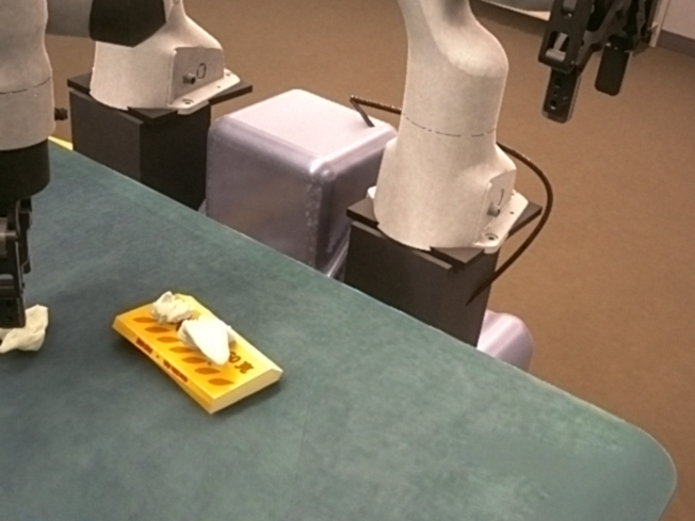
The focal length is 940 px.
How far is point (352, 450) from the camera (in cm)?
80.7
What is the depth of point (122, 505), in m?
0.718
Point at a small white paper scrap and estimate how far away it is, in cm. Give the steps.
Location: (174, 311)
Endpoints: (158, 323), (181, 300)
Size in pixels = sqrt((181 - 158)^2 + (323 - 300)^2) = 33 px
Real size: about 3.0 cm
Depth = focal length * real size / size in pixels = 940 * 3.0 / 33 = 85.5 cm
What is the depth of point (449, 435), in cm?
84.2
